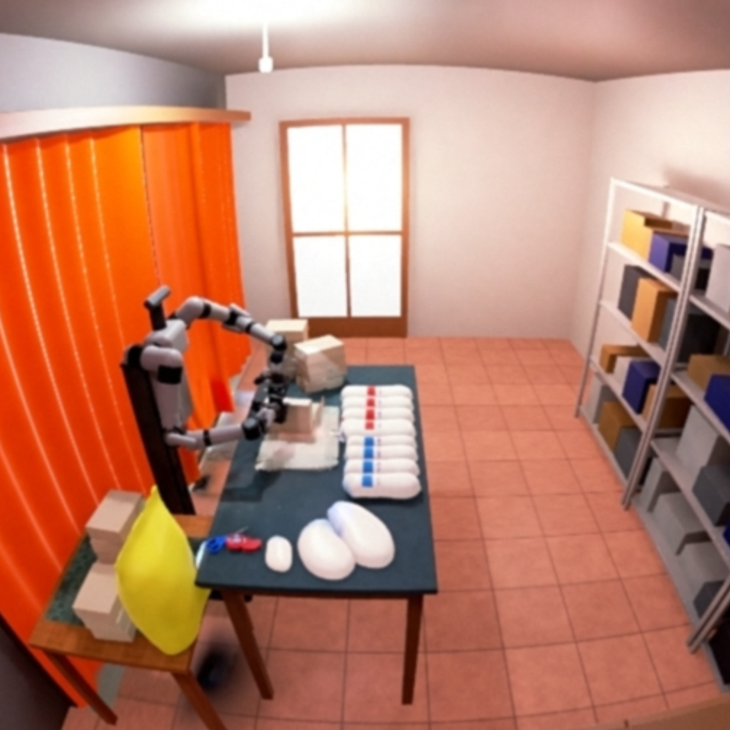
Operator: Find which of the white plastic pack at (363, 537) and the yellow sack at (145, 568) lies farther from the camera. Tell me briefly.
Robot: The white plastic pack, I'd say.
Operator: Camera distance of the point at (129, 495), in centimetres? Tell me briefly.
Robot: 155 centimeters.
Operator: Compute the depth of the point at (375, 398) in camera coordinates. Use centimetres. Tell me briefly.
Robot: Close to 216 centimeters.
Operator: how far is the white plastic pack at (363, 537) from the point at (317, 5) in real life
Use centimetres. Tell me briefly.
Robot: Close to 212 centimeters.
